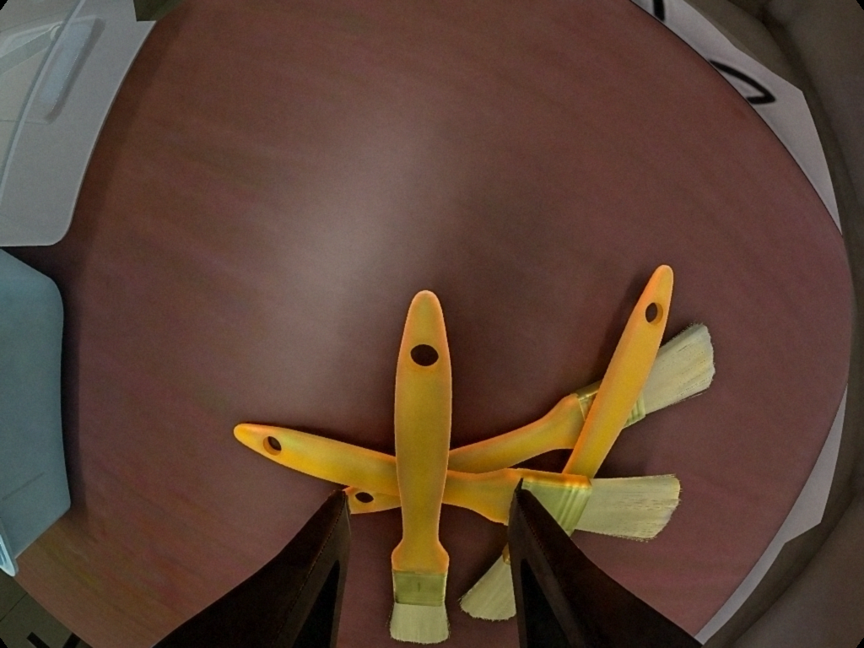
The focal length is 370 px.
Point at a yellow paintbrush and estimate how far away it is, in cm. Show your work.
Location: (432, 444)
Edge pixels: (396, 466), (447, 467)
Size in the image = sqrt((447 - 396)**2 + (467 - 466)**2) = 51 px
Real size ~ 1.5 cm
Depth = focal length * real size / size in the image = 370 * 1.5 / 51 = 10.9 cm
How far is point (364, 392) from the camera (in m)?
0.124
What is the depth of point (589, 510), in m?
0.110
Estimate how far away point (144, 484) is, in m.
0.122
